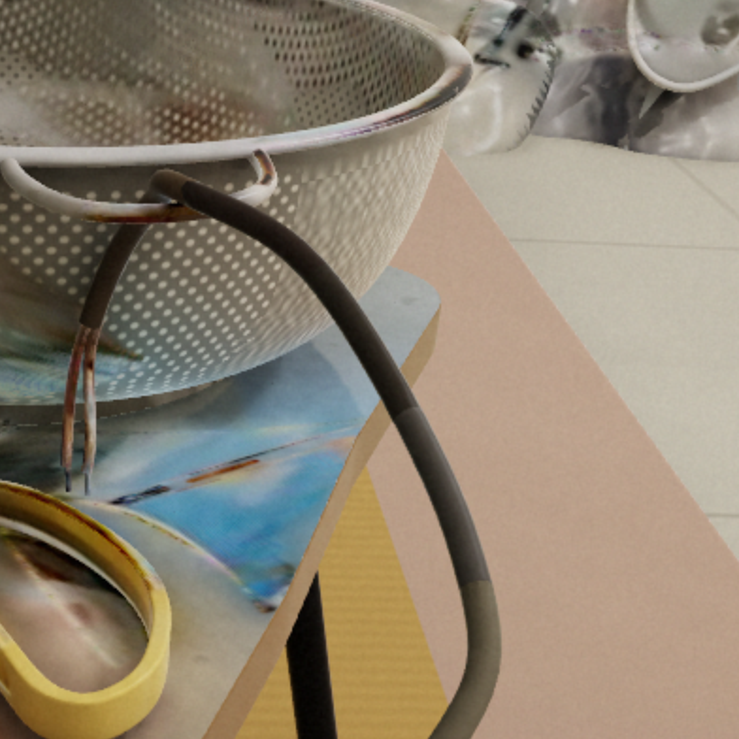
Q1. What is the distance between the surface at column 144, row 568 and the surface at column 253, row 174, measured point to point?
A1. approx 98mm

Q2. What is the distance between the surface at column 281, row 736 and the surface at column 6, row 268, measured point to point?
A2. approx 513mm

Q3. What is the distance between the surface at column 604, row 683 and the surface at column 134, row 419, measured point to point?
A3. approx 530mm

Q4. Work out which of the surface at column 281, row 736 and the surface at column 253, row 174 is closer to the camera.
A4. That's the surface at column 253, row 174.

